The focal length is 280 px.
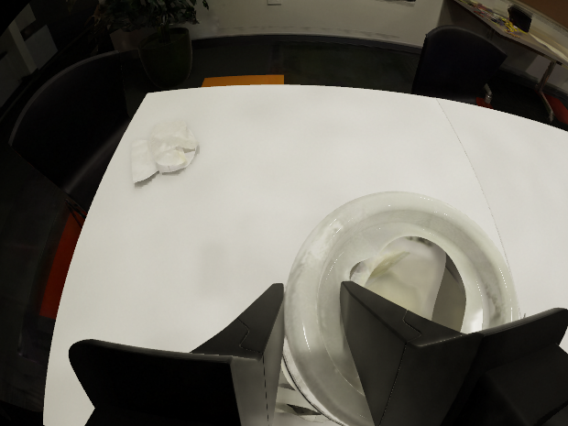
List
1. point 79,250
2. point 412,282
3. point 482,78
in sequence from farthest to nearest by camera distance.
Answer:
point 482,78, point 79,250, point 412,282

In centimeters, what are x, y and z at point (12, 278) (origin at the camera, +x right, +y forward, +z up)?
(-154.0, 105.7, -36.7)

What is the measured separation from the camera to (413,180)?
47.9 cm

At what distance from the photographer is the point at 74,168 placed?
31.87 inches

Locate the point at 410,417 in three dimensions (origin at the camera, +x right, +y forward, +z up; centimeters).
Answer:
(2.9, 4.8, -4.6)

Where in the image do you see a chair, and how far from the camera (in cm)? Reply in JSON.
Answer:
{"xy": [70, 103], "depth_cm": 71.3}

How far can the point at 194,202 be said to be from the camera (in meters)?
0.451

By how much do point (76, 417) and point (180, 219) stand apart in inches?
14.16

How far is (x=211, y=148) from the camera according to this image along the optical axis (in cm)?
51.7

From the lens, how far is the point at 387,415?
0.059m

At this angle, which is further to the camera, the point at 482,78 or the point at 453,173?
the point at 482,78

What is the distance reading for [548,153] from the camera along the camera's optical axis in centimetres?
55.1

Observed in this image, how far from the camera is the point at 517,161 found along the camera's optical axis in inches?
20.54

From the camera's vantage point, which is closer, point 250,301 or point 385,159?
point 250,301

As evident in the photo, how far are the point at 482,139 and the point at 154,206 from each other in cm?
72.4

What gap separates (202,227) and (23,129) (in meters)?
0.700

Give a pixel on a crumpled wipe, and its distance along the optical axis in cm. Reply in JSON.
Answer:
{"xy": [180, 142], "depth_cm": 49.0}

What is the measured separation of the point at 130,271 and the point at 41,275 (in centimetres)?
127.6

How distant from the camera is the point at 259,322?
0.227 feet
